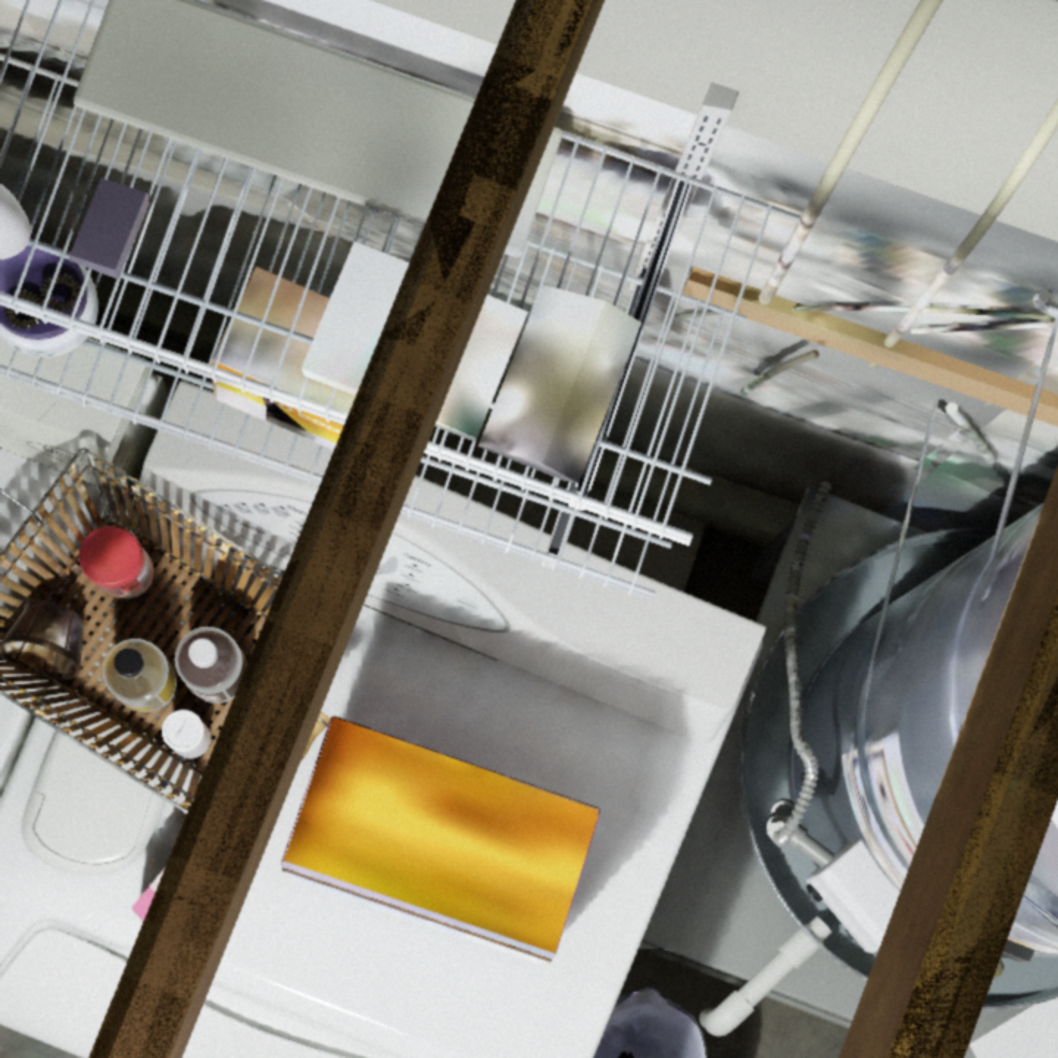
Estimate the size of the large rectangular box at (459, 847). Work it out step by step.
Physical span ≈ 27.8 cm
Edges: (304, 794), (576, 888)
Span in pixels = √((576 - 304)² + (888 - 794)²) = 288 px
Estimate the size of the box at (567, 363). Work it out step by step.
Physical span ≈ 15.5 cm
Edges: (527, 466), (594, 297)
Span in pixels = √((594 - 527)² + (466 - 297)²) = 182 px
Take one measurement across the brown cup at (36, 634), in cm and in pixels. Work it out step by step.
Physical span ≈ 7.4 cm
Edges: (11, 625), (80, 650)
Span in pixels = √((80 - 11)² + (650 - 625)²) = 73 px
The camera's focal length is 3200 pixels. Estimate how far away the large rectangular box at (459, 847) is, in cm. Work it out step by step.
Depth = focal length × physical span / span in pixels = 3200 × 27.8 / 288 = 308.9 cm
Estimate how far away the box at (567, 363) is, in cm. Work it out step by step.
Depth = focal length × physical span / span in pixels = 3200 × 15.5 / 182 = 272.5 cm
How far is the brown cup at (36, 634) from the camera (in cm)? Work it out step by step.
Depth = focal length × physical span / span in pixels = 3200 × 7.4 / 73 = 324.4 cm
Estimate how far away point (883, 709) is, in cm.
322.8
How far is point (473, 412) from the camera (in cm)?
271.4
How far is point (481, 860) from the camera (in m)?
3.10
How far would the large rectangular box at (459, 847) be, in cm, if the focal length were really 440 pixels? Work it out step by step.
Depth = focal length × physical span / span in pixels = 440 × 27.8 / 288 = 42.5 cm
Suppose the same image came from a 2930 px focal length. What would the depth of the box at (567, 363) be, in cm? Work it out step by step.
Depth = focal length × physical span / span in pixels = 2930 × 15.5 / 182 = 249.5 cm
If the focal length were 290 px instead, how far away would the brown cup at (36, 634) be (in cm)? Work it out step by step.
Depth = focal length × physical span / span in pixels = 290 × 7.4 / 73 = 29.4 cm
